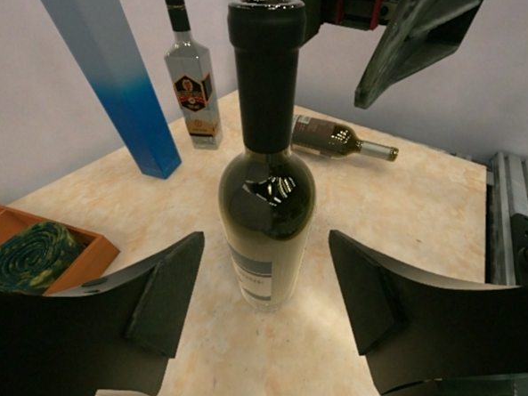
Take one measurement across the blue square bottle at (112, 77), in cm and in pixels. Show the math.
True size ~ 8.2 cm
Endpoints: (92, 89), (142, 60)
Size in the image = sqrt((142 - 92)**2 + (89 - 60)**2) = 58 px
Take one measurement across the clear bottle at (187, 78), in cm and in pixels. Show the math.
True size ~ 8.0 cm
Endpoints: (171, 81), (213, 74)
Size in the image = sqrt((213 - 171)**2 + (81 - 74)**2) = 43 px
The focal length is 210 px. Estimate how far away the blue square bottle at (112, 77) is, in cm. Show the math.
Depth = focal length * true size / size in the image = 210 * 8.2 / 58 = 29.7 cm
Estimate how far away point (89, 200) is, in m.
0.387
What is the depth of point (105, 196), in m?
0.395
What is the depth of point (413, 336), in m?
0.069
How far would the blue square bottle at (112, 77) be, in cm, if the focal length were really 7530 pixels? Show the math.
Depth = focal length * true size / size in the image = 7530 * 8.2 / 58 = 1064.6 cm
